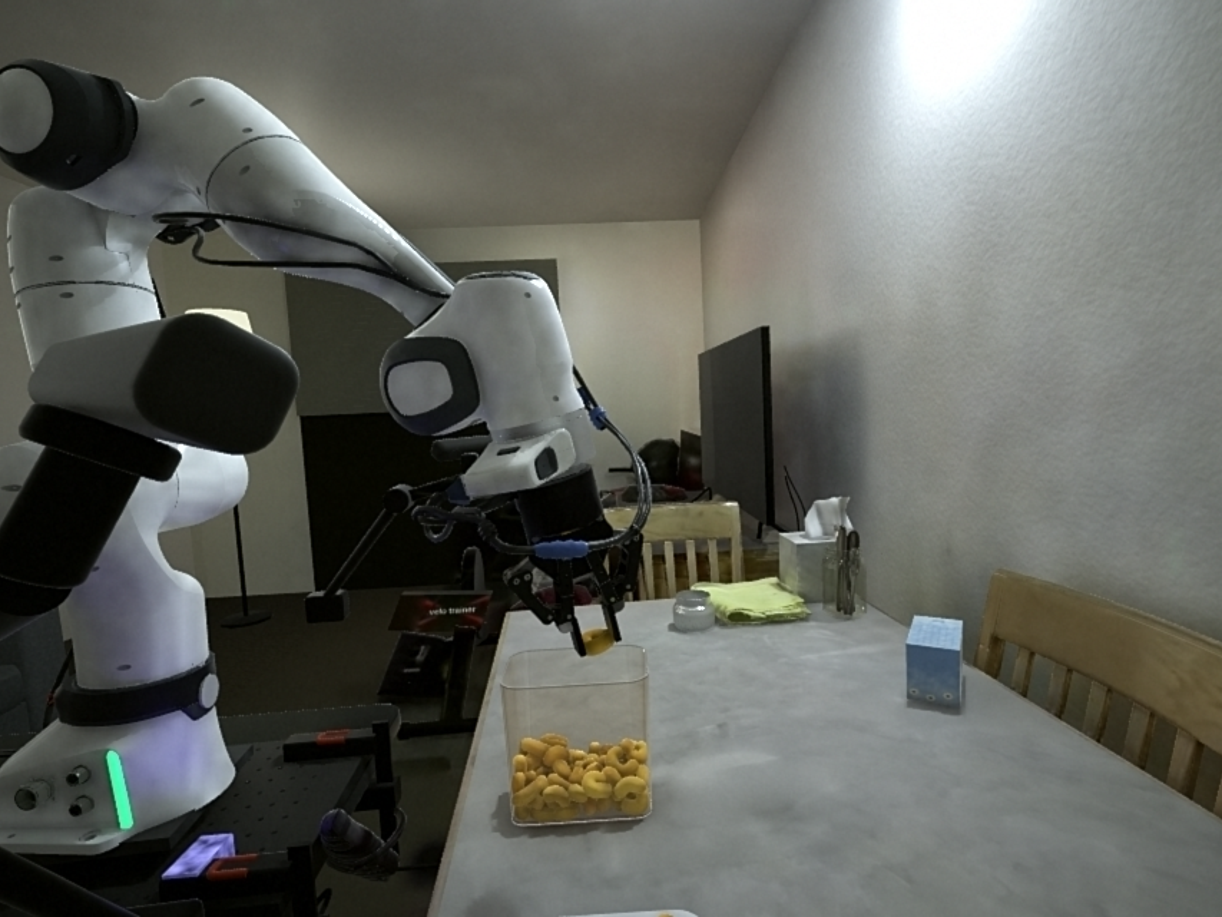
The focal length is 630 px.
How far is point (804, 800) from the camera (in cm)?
67.2
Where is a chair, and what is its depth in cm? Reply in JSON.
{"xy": [1123, 654], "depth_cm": 78.7}
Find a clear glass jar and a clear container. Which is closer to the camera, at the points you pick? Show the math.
Clear glass jar: pixel (847, 579), depth ≈ 119.8 cm
Clear container: pixel (608, 775), depth ≈ 64.3 cm
Depths: 64.3 < 119.8
Closer to the camera: clear container
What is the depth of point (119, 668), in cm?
61.3
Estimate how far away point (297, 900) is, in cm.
58.0
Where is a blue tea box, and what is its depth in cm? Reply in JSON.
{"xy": [936, 675], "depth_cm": 86.5}
